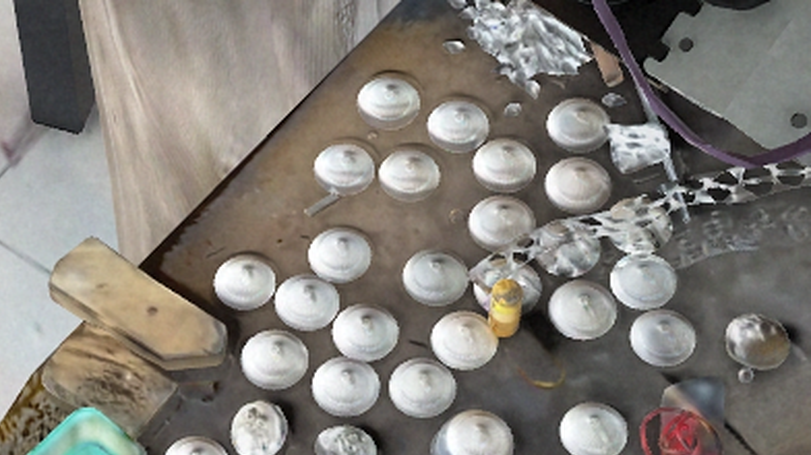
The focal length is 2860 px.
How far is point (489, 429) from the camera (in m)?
1.214
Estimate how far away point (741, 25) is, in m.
1.028
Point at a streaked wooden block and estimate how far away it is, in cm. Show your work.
Location: (94, 375)
Opposite edges: (59, 349), (159, 414)
Apparent span = √((159 − 59)² + (414 − 349)²) = 119 px
True span ≈ 5.4 cm
Depth = focal length × true span / apparent span = 2860 × 5.4 / 119 = 129.8 cm
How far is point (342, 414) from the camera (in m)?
1.229
